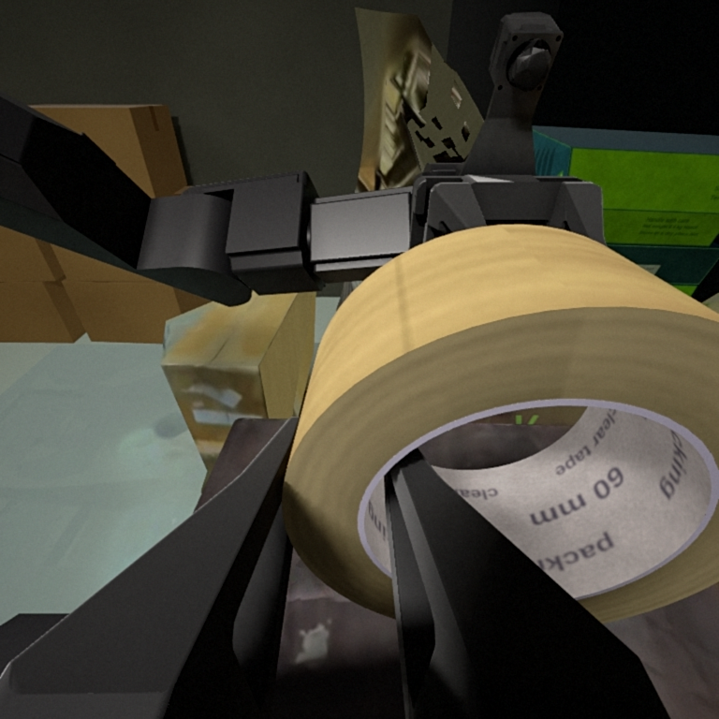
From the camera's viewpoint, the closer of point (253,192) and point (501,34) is point (501,34).
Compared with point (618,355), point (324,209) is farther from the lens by thirty-one centimetres.
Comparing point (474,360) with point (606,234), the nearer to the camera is point (474,360).
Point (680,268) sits sixty-three centimetres from the camera.
